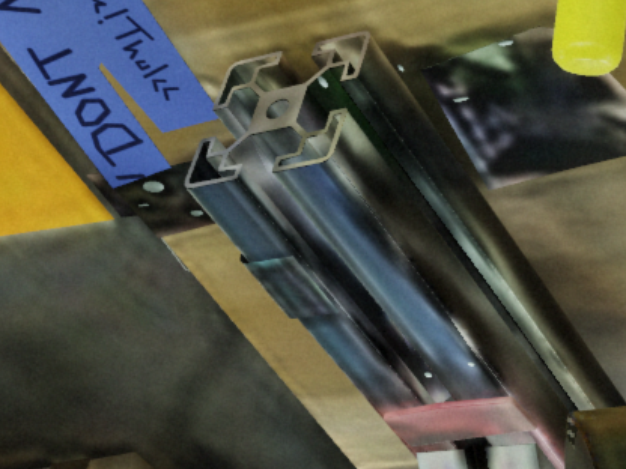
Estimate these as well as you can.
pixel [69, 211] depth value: 1856 mm.
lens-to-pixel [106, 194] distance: 499 mm.
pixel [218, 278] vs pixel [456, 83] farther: Pixel [218, 278].
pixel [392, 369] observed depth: 453 mm.
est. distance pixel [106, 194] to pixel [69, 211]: 1373 mm.
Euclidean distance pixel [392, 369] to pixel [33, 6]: 136 mm.
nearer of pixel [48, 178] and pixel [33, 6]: Pixel [33, 6].
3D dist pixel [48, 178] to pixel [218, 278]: 1325 mm.
